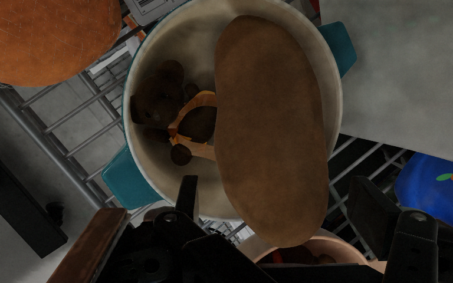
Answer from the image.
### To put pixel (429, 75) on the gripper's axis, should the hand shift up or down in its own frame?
Up.

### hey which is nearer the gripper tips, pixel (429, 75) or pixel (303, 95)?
Pixel (303, 95).

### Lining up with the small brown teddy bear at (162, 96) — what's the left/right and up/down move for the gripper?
Left: 5.9 centimeters and up: 3.9 centimeters.

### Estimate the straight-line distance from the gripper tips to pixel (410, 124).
9.3 centimeters.

